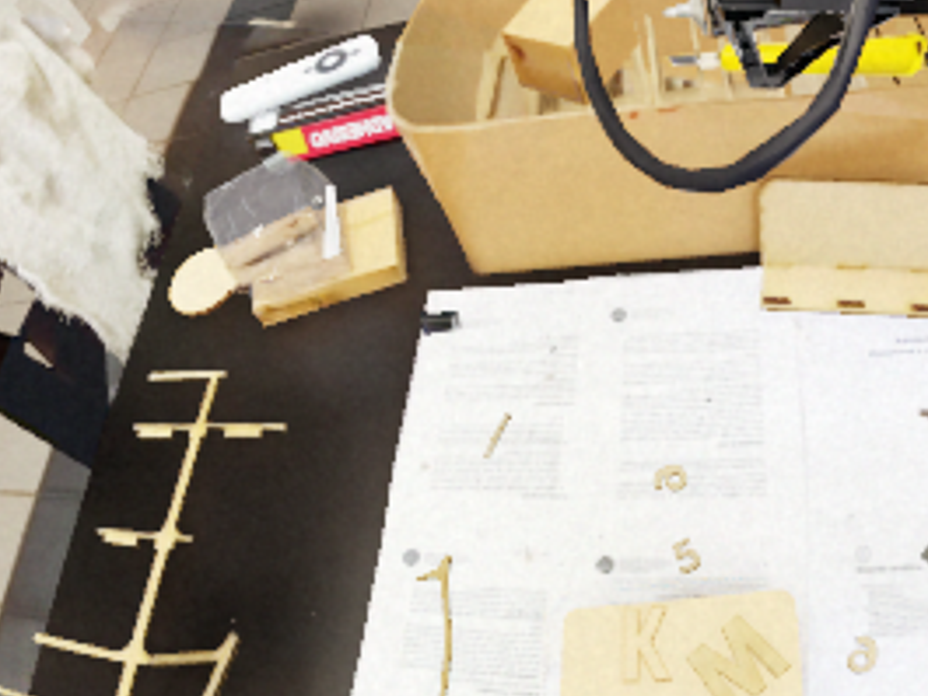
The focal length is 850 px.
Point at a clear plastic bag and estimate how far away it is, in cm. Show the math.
Pixel: (264, 208)
Edge pixels: (257, 167), (296, 286)
Apparent span = √((296 − 257)² + (286 − 167)²) = 125 px
True span ≈ 7.8 cm
Depth = focal length × true span / apparent span = 850 × 7.8 / 125 = 53.0 cm
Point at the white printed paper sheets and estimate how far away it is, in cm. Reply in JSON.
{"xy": [628, 358], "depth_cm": 42.7}
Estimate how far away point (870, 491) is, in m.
0.337
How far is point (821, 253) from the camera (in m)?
0.401
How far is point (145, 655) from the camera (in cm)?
43.1
